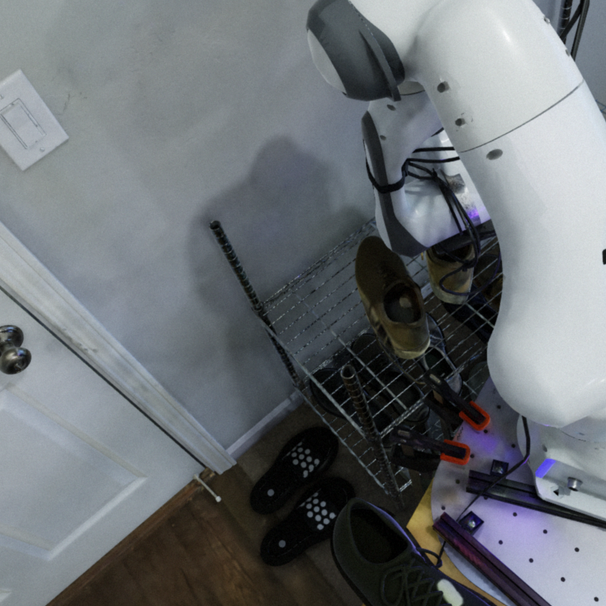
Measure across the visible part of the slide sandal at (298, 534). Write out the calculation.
True span ≈ 29.0 cm
Opposite edges: (270, 566), (347, 481)
Span in pixels = √((347 - 270)² + (566 - 481)²) = 115 px
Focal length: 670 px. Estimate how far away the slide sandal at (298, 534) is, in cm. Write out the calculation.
Depth = focal length · true span / span in pixels = 670 · 29.0 / 115 = 169.0 cm
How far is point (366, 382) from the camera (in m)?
1.74
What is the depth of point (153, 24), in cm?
92.1
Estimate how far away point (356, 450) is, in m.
1.84
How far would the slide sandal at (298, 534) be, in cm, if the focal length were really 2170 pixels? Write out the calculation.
Depth = focal length · true span / span in pixels = 2170 · 29.0 / 115 = 547.2 cm
